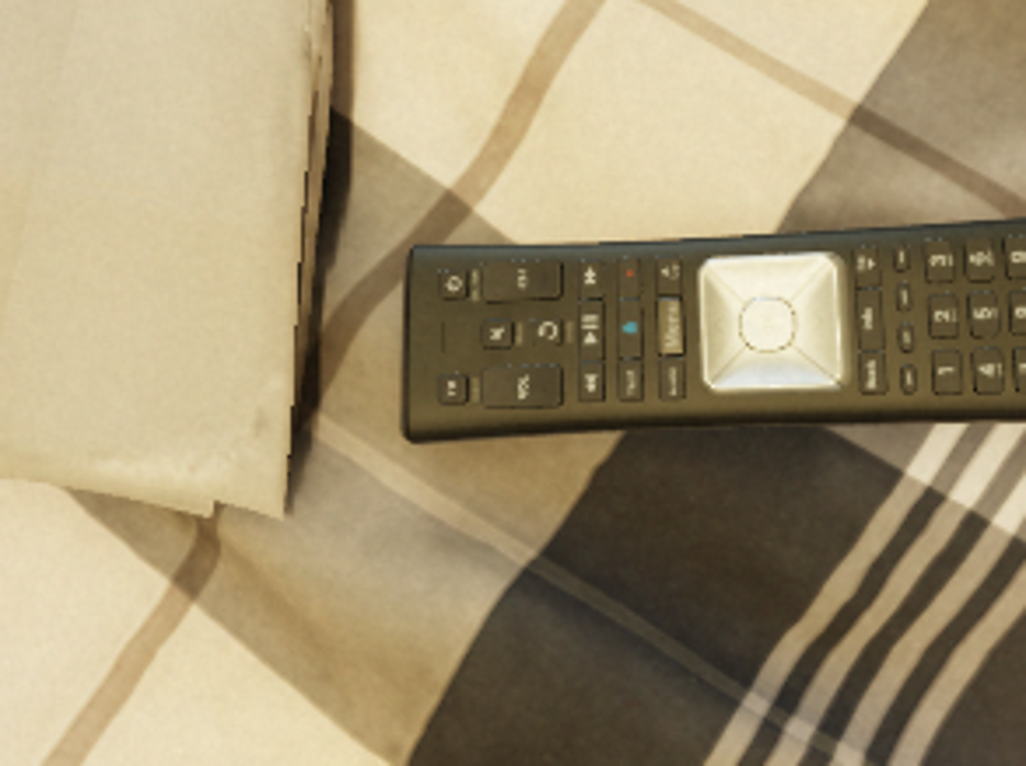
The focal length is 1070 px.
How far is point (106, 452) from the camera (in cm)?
26.8
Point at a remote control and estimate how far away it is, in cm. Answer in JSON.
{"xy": [677, 355], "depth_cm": 25.6}
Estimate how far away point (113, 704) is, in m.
0.293
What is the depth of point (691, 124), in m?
0.287
